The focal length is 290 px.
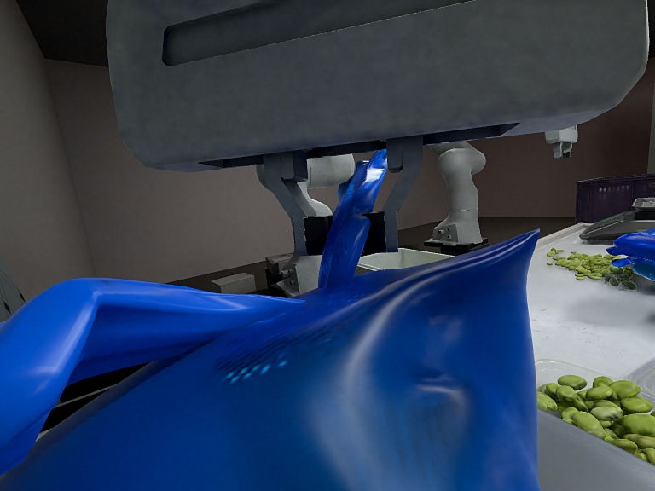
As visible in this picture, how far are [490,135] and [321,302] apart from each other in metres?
0.104

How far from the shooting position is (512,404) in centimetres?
8.3

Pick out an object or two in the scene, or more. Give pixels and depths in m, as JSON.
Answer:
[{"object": "blue bag", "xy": [635, 249], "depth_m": 0.507}]

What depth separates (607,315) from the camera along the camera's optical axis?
54.2 cm

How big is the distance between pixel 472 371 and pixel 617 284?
0.843 m

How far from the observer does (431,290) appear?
85 mm

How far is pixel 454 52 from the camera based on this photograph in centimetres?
10.0

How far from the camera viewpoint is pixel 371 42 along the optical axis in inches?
4.16

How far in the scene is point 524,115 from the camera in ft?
0.327

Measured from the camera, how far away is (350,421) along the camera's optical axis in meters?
0.051

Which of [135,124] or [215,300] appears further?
[135,124]

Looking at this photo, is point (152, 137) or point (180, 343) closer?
point (180, 343)

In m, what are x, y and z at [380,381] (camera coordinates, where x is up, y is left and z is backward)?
(-0.029, -0.011, -0.062)

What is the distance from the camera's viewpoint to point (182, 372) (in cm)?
6.3

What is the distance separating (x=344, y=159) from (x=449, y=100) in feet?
2.170

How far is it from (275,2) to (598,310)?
0.737 meters

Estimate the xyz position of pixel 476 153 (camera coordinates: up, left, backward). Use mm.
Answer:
(376, -605, -1195)
